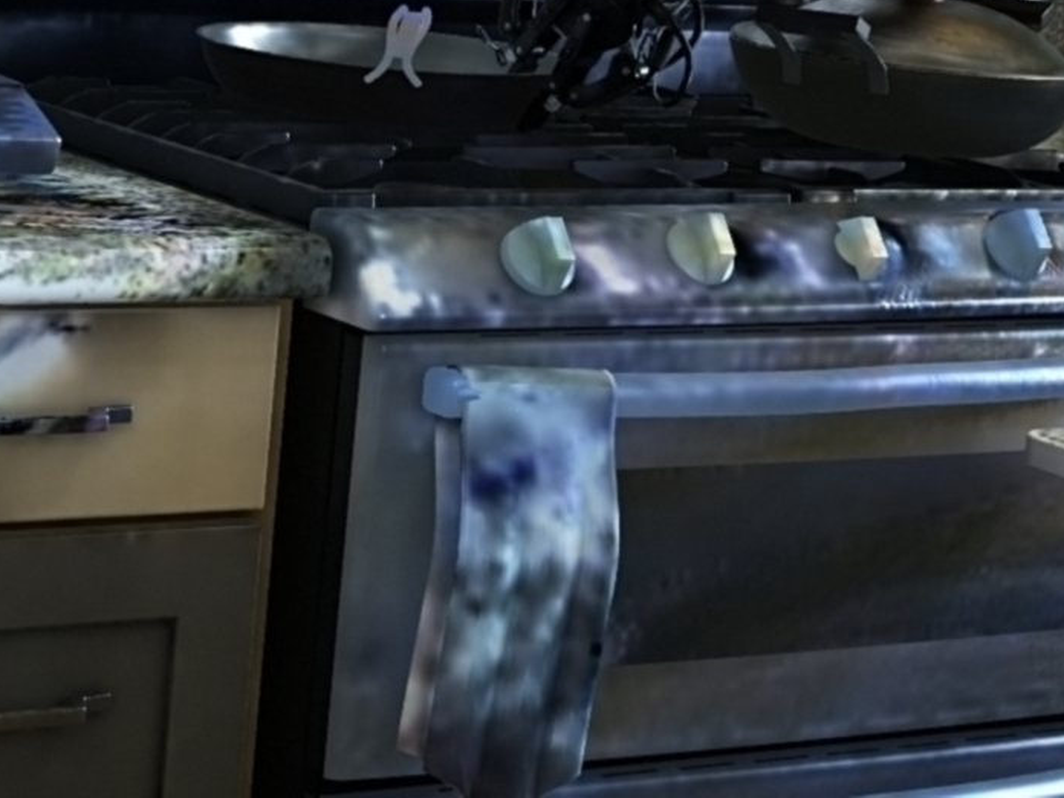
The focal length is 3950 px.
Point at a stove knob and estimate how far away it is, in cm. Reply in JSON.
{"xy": [538, 254], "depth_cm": 243.1}
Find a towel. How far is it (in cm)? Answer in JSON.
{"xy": [499, 687], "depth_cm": 240.2}
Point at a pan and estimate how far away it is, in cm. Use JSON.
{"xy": [434, 84], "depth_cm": 266.5}
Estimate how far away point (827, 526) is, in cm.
259.5
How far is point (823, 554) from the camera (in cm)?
259.8
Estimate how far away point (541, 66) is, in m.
2.85
